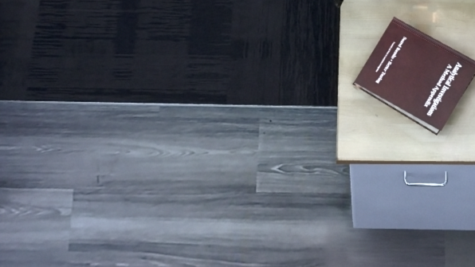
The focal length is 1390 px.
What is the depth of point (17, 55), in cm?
432.2
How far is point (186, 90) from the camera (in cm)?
427.7
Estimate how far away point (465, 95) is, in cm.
334.9
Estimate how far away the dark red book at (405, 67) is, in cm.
339.0
